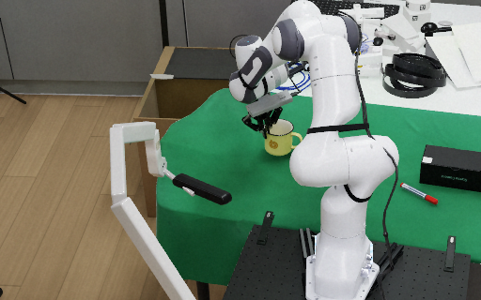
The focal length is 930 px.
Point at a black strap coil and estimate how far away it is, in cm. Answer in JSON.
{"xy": [427, 67], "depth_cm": 333.5}
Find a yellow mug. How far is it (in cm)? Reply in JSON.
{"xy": [281, 139], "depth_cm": 288.0}
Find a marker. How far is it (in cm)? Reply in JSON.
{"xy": [414, 190], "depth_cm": 274.2}
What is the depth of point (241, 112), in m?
3.16
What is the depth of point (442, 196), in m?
2.74
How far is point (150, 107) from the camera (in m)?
3.84
